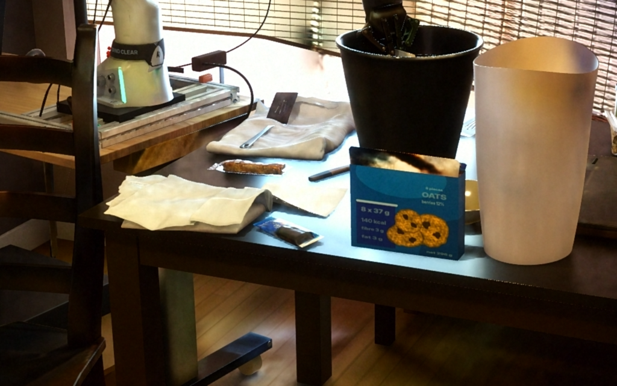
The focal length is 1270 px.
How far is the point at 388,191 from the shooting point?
6.788 feet

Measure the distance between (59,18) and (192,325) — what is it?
1.389 meters

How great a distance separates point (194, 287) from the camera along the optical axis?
12.743ft

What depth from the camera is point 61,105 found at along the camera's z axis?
113.38 inches

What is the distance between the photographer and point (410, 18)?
2.391m

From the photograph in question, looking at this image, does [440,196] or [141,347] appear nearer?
[440,196]

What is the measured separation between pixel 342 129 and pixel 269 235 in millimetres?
584

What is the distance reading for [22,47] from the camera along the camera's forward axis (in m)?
4.043

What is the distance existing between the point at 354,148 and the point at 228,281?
1904 mm

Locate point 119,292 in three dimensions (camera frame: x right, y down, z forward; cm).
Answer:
(-35.7, 18.9, 239.5)

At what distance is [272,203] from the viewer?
229.2 cm

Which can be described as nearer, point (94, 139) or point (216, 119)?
point (94, 139)

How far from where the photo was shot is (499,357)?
3.396 meters

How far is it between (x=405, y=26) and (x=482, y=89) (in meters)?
0.485

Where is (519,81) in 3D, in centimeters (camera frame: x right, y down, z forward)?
(31.6, -16.6, 189.3)

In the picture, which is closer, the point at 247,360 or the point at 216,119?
the point at 216,119

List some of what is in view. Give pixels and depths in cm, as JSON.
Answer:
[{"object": "small blue cardboard box", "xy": [421, 193], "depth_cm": 204.7}, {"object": "dark chair", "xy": [40, 351], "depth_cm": 246.3}, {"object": "white paper napkin", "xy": [290, 198], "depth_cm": 236.0}, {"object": "white translucent bin", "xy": [544, 129], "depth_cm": 192.2}, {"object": "small blue packet", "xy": [275, 229], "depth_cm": 216.8}, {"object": "white folded cloth", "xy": [184, 210], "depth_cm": 223.8}]

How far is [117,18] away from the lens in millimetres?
2807
